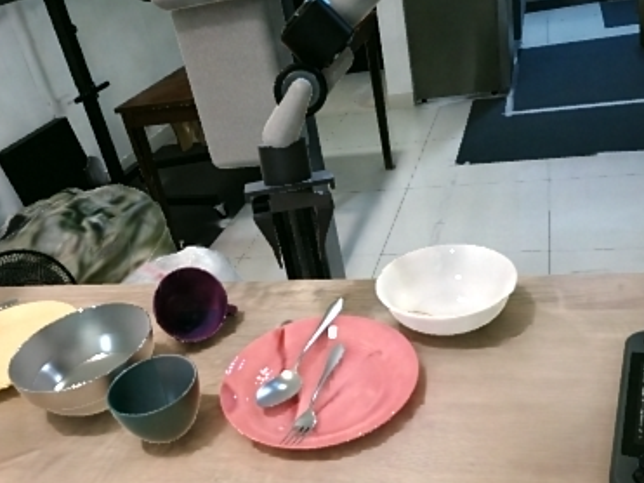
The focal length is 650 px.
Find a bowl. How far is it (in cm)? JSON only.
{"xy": [80, 367], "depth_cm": 84.5}
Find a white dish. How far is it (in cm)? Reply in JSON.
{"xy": [427, 284], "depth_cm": 83.7}
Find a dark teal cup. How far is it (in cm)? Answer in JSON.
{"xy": [165, 388], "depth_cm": 74.2}
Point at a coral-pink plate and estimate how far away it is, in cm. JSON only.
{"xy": [337, 407], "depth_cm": 69.2}
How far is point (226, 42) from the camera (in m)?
1.03
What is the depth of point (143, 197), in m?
2.26
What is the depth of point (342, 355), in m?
0.77
